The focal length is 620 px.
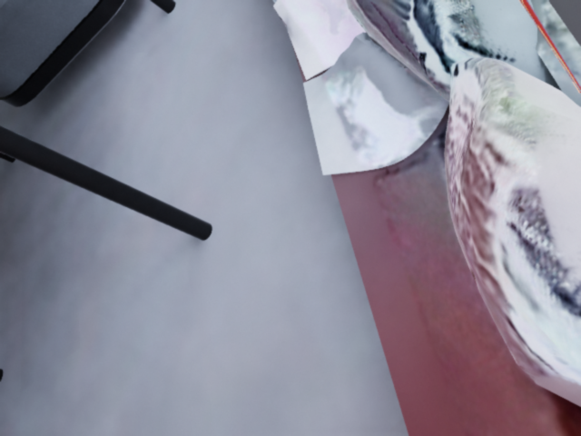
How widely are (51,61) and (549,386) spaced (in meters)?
1.42

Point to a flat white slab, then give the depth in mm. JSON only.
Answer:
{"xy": [363, 118], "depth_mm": 651}

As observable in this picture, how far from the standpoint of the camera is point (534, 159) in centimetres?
40.6

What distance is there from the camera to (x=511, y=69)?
47.0 cm

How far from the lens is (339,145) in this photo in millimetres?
668

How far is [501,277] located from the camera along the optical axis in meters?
0.43

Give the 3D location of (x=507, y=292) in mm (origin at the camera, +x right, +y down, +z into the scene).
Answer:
(149, 51, 430)

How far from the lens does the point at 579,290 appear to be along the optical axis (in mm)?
390

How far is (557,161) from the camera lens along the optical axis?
0.40 meters

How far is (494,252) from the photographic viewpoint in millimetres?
432

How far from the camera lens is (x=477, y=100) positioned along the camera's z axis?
0.48m

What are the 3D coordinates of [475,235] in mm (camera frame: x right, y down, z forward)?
(134, 13, 451)

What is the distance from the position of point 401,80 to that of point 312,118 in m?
0.13

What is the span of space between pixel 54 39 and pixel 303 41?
37.23 inches

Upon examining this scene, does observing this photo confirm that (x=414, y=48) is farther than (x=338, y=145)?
No

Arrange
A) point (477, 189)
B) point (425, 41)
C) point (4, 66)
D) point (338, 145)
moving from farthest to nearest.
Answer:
point (4, 66)
point (338, 145)
point (425, 41)
point (477, 189)

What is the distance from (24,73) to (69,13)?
21.3 cm

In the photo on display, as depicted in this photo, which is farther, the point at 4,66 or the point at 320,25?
the point at 4,66
